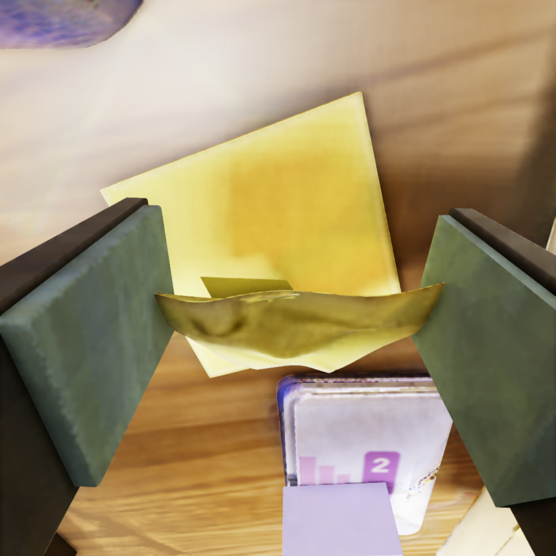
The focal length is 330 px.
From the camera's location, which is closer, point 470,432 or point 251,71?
point 470,432

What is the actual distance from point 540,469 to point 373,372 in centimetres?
9.8

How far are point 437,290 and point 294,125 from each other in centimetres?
5.5

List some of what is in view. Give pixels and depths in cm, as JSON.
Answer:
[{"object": "small crumpled yellow paper", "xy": [246, 330], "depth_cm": 6.5}]

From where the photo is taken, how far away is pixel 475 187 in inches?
3.86

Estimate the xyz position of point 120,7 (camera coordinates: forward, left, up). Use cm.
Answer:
(7.6, 3.6, 6.2)

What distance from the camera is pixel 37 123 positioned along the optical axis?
9.4 centimetres

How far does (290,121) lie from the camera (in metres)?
0.09

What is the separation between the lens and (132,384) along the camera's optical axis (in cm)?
5.5

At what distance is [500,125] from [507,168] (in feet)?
0.04

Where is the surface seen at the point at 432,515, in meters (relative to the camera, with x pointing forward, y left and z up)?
(0.183, -0.085, -0.131)

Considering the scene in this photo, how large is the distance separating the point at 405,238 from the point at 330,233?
0.03 m

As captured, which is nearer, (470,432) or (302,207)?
(470,432)

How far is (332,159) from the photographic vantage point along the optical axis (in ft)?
0.29

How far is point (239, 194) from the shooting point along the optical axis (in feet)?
0.31

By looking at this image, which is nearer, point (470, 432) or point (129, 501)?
point (470, 432)

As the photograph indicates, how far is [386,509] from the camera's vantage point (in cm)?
13.6

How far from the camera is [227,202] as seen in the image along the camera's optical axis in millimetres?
96
